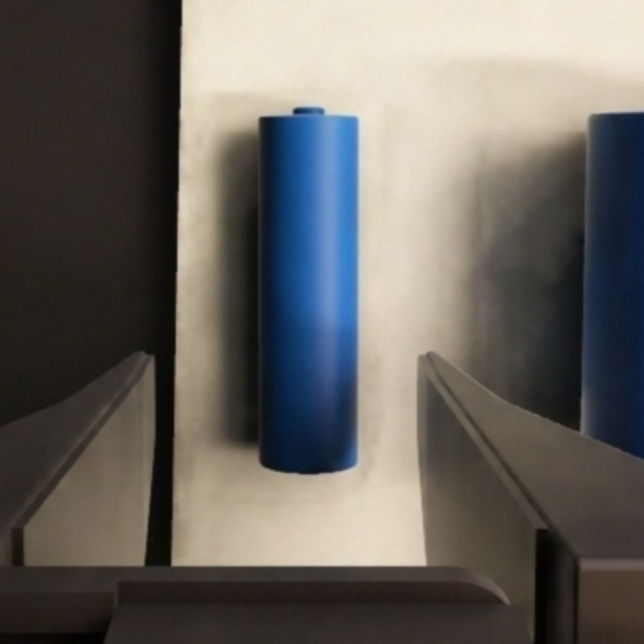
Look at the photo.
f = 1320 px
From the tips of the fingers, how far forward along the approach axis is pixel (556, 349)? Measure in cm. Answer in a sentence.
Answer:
The forward offset of pixel (556, 349) from the gripper's fingertips along the approach axis is 1.7 cm.
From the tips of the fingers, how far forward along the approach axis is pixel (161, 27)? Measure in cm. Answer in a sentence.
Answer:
The forward offset of pixel (161, 27) from the gripper's fingertips along the approach axis is 2.8 cm.
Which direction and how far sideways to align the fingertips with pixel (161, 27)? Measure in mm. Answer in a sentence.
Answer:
Lining my fingers up with pixel (161, 27) takes a sideways move of 19 mm left.
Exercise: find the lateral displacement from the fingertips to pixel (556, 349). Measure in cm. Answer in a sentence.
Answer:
The side-to-side move that centers the gripper on pixel (556, 349) is 4.0 cm right.
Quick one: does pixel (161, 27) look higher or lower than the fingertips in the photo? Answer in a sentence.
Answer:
Pixel (161, 27) is higher in the photo.
